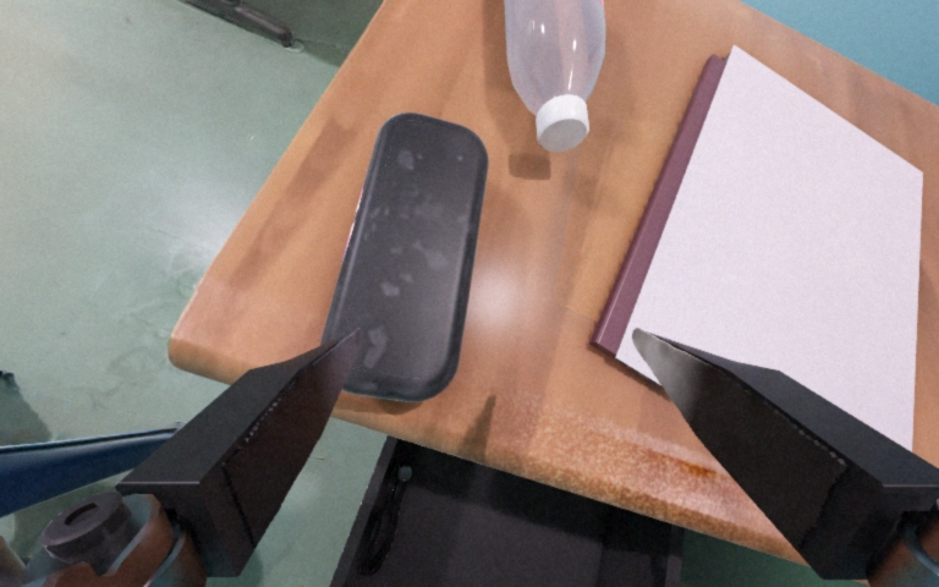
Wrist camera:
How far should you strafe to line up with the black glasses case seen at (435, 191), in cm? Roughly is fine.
3 cm left

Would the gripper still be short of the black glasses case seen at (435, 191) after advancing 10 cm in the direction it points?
no

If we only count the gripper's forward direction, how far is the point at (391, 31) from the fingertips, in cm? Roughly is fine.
18 cm

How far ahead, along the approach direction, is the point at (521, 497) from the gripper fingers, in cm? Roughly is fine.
18 cm

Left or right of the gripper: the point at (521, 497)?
right

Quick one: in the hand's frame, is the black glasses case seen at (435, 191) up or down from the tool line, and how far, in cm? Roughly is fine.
4 cm up

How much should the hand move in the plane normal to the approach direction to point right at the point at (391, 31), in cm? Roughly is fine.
6 cm left, 15 cm up

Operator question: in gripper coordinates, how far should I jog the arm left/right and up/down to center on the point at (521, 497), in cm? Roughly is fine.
6 cm right, 33 cm down

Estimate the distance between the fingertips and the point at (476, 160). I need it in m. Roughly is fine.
0.10 m

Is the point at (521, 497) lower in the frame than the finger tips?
yes

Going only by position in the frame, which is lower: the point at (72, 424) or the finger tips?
the point at (72, 424)

